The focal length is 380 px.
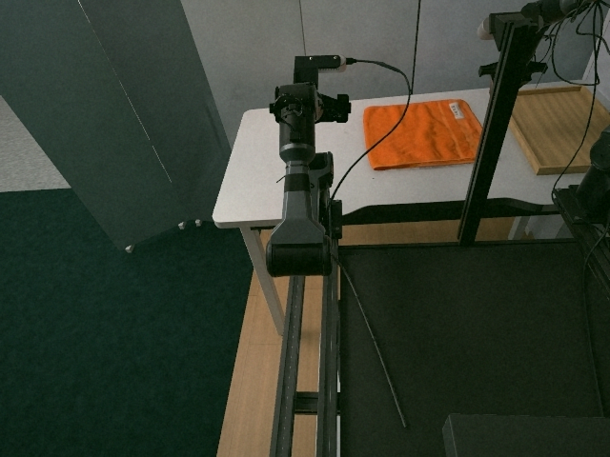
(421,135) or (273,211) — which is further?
(421,135)

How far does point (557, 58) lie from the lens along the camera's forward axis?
4.439ft

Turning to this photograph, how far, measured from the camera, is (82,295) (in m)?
1.876

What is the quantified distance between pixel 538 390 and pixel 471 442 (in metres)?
0.184

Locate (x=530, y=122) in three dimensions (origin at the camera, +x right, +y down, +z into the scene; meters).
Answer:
(0.679, -0.320, 1.145)

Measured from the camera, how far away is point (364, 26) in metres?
1.332

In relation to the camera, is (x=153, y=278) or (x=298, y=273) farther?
(x=153, y=278)

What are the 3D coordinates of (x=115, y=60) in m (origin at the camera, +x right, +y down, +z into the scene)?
(-0.742, -0.660, 1.491)

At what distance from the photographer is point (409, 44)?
137.7 centimetres

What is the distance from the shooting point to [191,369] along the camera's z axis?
1.535 m

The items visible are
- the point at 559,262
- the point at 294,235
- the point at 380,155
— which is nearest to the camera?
the point at 294,235

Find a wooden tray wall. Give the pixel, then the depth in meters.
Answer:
(571, 89), 1.226 meters

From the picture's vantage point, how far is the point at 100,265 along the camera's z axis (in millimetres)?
2006

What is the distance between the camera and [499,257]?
80.9 centimetres

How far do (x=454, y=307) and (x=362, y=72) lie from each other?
1.033 metres

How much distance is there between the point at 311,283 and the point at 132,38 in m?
1.220

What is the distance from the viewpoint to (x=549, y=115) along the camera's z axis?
45.53 inches

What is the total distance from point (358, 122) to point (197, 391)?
3.838 ft
